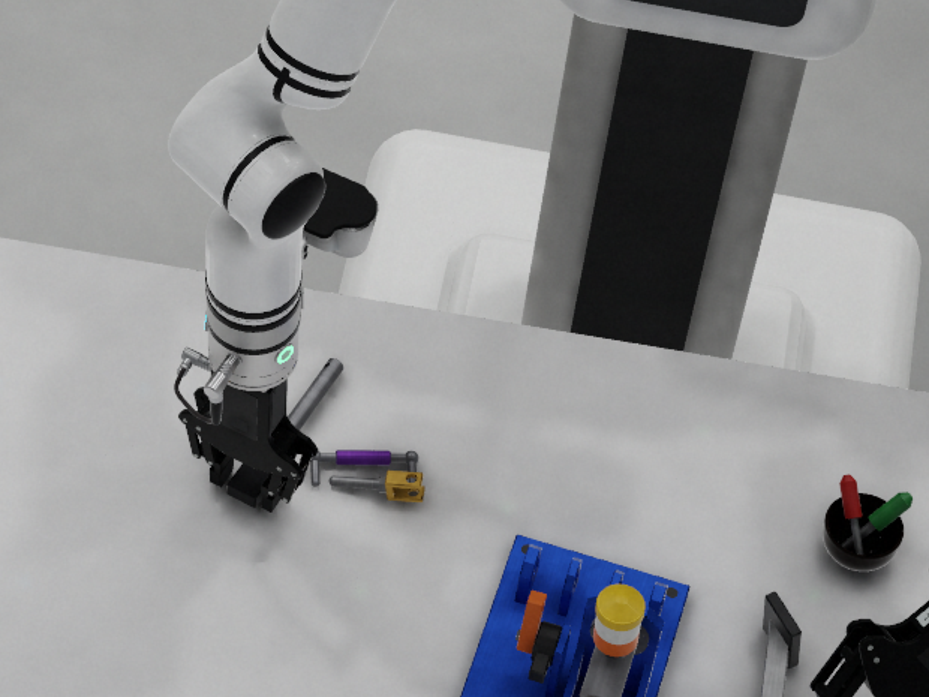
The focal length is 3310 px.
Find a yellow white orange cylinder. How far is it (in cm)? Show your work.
Position in the image: (618, 624)
Edge pixels: (616, 656), (622, 584)
Span in the image = √((622 − 616)² + (656 − 584)²) = 72 px
Physical span ≈ 4.6 cm
Distance = focal length × physical span / span in the image = 3310 × 4.6 / 72 = 211.5 cm
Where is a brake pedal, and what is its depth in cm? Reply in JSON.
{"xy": [776, 619], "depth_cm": 207.6}
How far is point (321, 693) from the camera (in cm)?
207.8
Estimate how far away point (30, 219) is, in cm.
328.6
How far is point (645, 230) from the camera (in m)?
2.52
